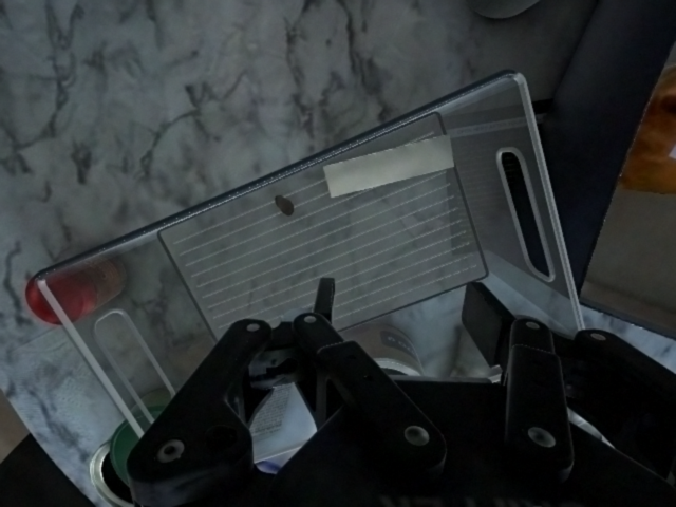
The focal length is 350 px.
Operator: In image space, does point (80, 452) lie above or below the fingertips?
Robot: Below.
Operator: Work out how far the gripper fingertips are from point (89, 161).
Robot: 27 cm.
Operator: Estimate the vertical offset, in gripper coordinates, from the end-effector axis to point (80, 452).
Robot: Down by 24 cm.
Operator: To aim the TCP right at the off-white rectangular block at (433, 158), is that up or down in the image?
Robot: Up.
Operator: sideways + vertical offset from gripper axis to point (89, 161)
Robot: Left by 23 cm, up by 5 cm.
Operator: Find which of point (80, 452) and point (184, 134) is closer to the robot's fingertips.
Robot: Point (184, 134).
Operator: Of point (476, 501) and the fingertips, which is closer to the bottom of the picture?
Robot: Point (476, 501).
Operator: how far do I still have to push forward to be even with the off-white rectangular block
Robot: 11 cm.
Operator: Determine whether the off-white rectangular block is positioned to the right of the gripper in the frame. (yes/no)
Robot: Yes.
